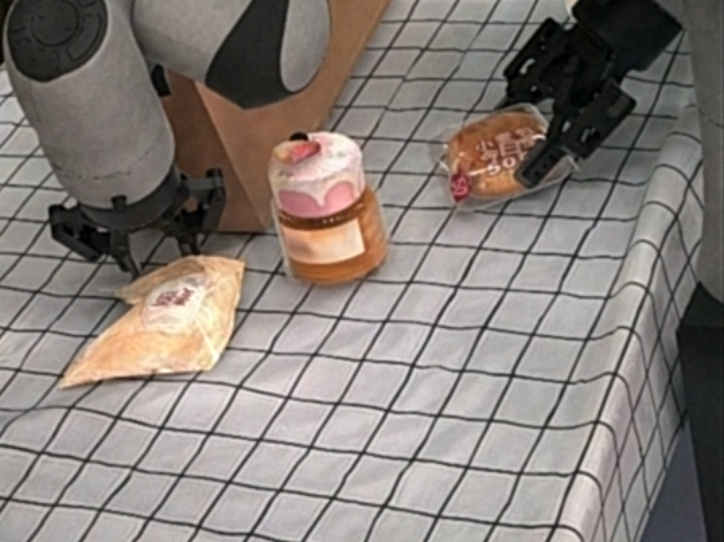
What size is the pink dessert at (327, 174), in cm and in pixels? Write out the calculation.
True span ≈ 7.1 cm
Opposite edges: (268, 174), (364, 174)
Span in pixels = 364 - 268 = 96 px
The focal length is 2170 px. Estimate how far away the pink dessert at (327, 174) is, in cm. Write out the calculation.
Depth = focal length · true span / span in pixels = 2170 · 7.1 / 96 = 160.5 cm
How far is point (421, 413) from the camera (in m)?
1.48
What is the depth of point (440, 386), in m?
1.50
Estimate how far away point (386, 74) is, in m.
1.88
